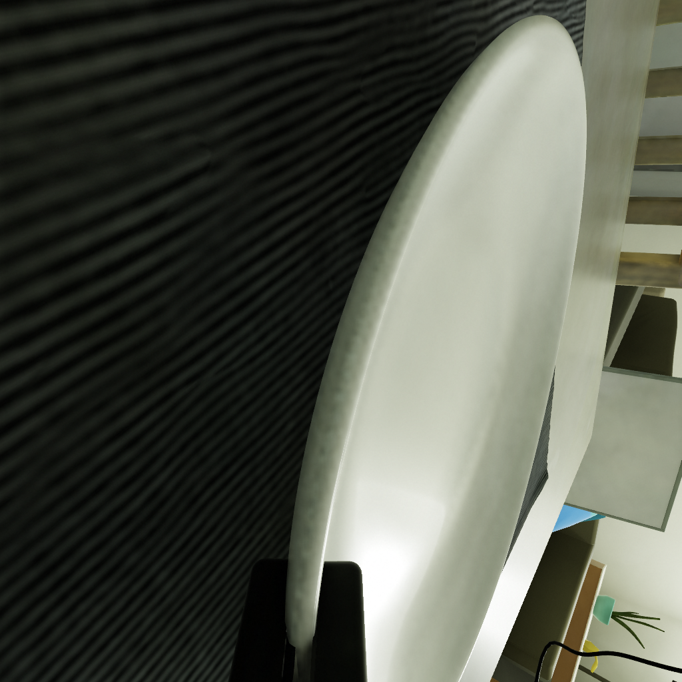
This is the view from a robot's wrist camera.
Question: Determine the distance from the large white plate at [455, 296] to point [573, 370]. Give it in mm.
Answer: 305 mm

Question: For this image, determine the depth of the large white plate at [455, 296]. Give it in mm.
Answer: 141 mm

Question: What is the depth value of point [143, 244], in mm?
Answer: 75 mm

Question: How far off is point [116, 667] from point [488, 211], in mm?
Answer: 139 mm

